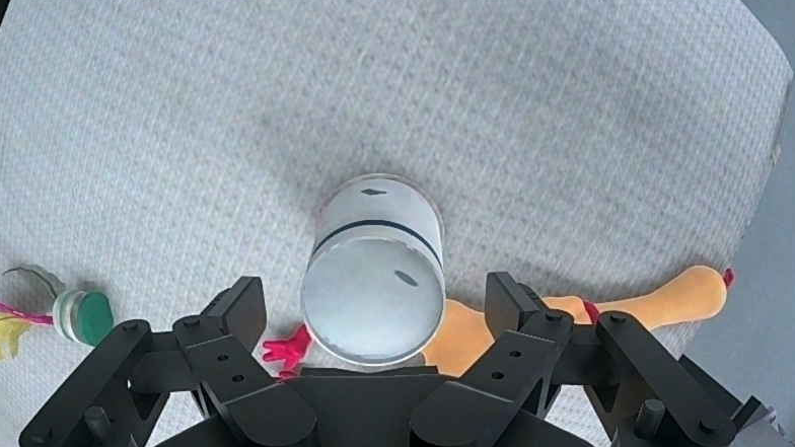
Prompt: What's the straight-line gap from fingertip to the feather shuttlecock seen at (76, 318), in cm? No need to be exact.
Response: approx 22 cm

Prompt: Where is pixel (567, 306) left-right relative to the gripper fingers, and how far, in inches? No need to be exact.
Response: Approximately 4 in right.

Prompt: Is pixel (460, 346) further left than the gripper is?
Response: no

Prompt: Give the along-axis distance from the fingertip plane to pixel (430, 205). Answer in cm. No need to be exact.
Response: Still 7 cm.

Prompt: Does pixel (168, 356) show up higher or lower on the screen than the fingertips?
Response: Pixel (168, 356) is lower in the photo.

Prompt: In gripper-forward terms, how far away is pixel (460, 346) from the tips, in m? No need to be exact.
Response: Around 0.03 m to go.

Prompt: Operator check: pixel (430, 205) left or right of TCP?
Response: Right for pixel (430, 205).

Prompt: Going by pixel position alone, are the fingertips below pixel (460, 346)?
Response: No.

